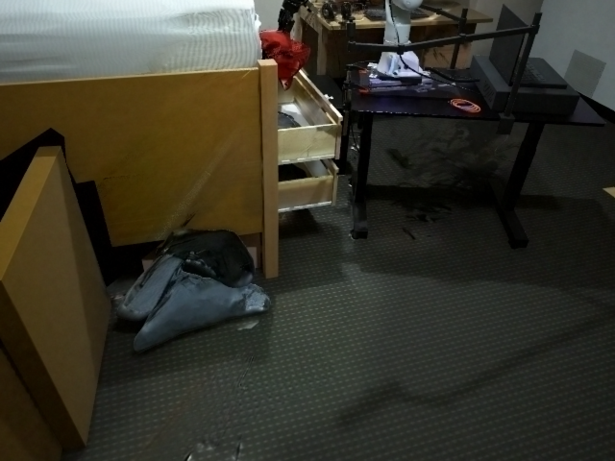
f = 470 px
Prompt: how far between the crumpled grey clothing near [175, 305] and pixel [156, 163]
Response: 0.55m

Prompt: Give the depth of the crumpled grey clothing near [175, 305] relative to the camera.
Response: 1.82m

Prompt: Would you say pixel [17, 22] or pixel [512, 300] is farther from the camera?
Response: pixel [512, 300]

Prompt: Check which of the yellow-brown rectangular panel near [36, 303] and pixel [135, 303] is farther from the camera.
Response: pixel [135, 303]

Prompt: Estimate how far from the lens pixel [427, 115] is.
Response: 2.02m

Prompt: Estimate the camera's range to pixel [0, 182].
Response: 1.62m

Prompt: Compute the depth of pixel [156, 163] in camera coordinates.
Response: 1.75m

